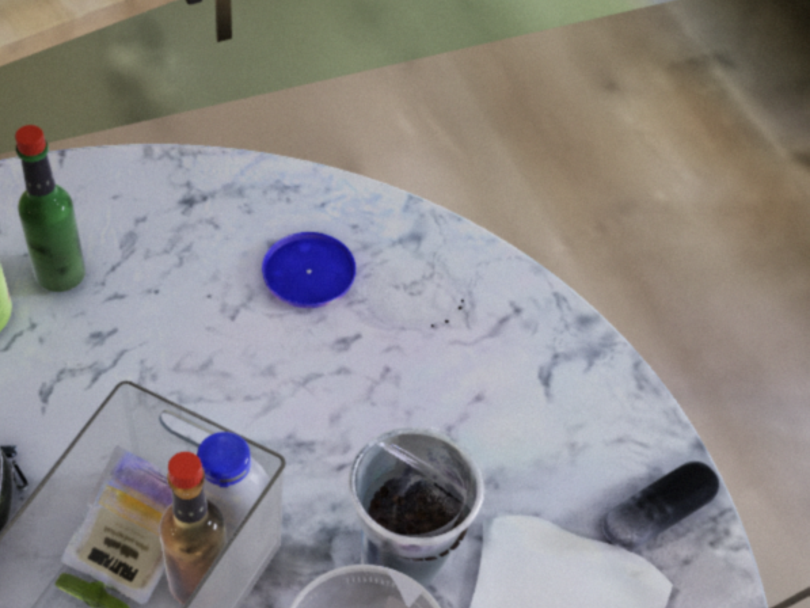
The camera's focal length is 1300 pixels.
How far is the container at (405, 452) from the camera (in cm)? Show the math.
Real size ≈ 9.6 cm
Edges: (348, 476), (470, 523)
Size in pixels = √((470 − 348)² + (523 − 476)²) = 131 px
Depth = focal length × real size ÷ size in pixels = 1300 × 9.6 ÷ 131 = 95.3 cm
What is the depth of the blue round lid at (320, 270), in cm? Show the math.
Real size ≈ 8.9 cm
Edges: (261, 270), (355, 270)
Size in pixels = 355 − 261 = 94 px
Depth = focal length × real size ÷ size in pixels = 1300 × 8.9 ÷ 94 = 123.1 cm
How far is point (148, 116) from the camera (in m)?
2.346
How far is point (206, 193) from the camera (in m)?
1.282
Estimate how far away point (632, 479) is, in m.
1.110
